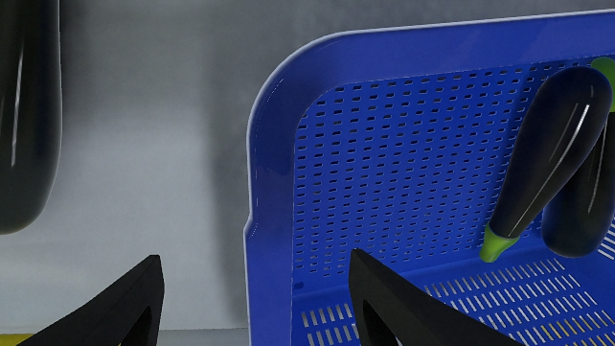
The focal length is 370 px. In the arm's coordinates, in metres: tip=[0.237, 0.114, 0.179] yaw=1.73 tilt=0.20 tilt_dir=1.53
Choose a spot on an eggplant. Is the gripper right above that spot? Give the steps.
Eggplant: at (8, 123)
Going straight down, the gripper lands at: (209, 114)
Error right in the image: about -0.097 m
Error up in the image: about 0.021 m (measured in the arm's xy plane; from this camera angle, the point appears below the landing spot)
Image right, in the arm's axes = (cos(yaw), sin(yaw)) = (cos(1.73), sin(1.73)) = (-0.159, 0.987)
Image up, in the arm's axes = (-sin(yaw), cos(yaw)) = (-0.987, -0.159)
Move = error right * image right + error up * image up = -0.097 * (-0.159, 0.987) + 0.021 * (-0.987, -0.159) = (-0.005, -0.099) m
New position = tip + move = (0.237, 0.114) + (-0.005, -0.099) = (0.232, 0.015) m
Length of the move = sqrt((-0.005)^2 + (-0.099)^2) = 0.099 m
Lined up (within 0.02 m)? 0.099 >= 0.02, so no
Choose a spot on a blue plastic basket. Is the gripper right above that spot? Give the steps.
Blue plastic basket: at (462, 56)
Going straight down, the gripper lands at: (209, 114)
Error right in the image: about 0.082 m
Error up in the image: about 0.054 m
Image right, in the arm's axes = (cos(yaw), sin(yaw)) = (cos(1.73), sin(1.73)) = (-0.159, 0.987)
Image up, in the arm's axes = (-sin(yaw), cos(yaw)) = (-0.987, -0.159)
Move = error right * image right + error up * image up = 0.082 * (-0.159, 0.987) + 0.054 * (-0.987, -0.159) = (-0.066, 0.072) m
New position = tip + move = (0.237, 0.114) + (-0.066, 0.072) = (0.171, 0.186) m
Length of the move = sqrt((-0.066)^2 + 0.072^2) = 0.098 m
Lined up (within 0.02 m)? 0.098 >= 0.02, so no
